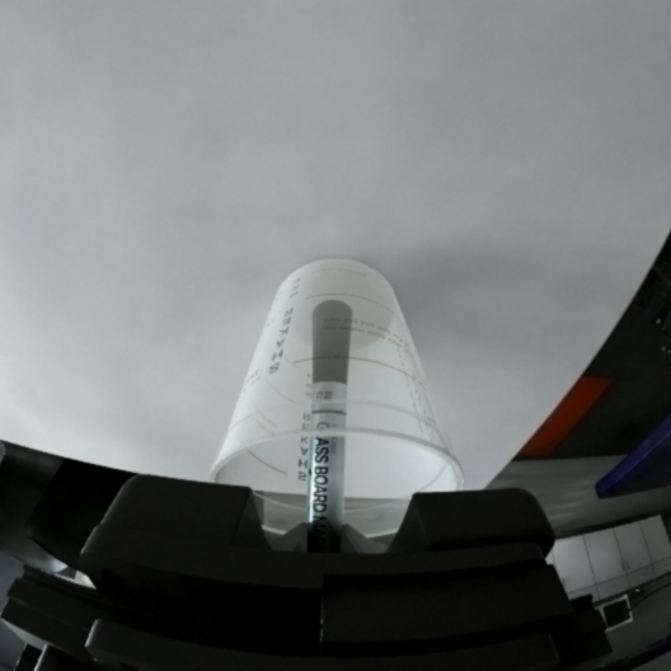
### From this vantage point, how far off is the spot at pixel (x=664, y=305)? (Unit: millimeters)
around 225 mm

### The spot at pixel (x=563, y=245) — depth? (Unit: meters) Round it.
around 0.18 m

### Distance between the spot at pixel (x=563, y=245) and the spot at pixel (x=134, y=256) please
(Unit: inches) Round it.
around 9 in

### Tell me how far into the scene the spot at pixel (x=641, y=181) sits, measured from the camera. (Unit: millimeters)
around 148 mm

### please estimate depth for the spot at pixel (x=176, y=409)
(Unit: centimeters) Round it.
around 27 cm

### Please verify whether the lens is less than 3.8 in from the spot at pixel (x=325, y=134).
nope

